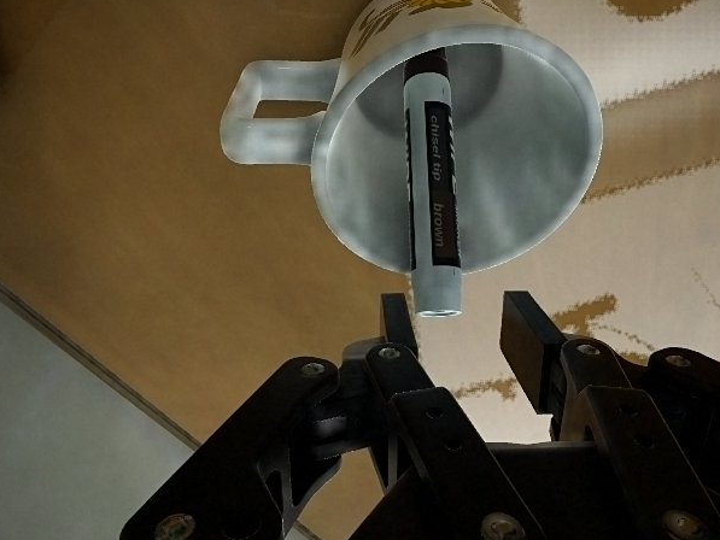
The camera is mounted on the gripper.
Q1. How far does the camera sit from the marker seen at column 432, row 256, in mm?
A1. about 186mm

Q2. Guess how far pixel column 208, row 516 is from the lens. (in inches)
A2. about 3.2in

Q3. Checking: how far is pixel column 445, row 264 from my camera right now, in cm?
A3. about 18.6cm

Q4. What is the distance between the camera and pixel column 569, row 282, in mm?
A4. about 345mm

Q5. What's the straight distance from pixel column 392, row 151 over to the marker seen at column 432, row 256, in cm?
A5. about 7.7cm

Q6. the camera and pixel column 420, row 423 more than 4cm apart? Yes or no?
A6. yes

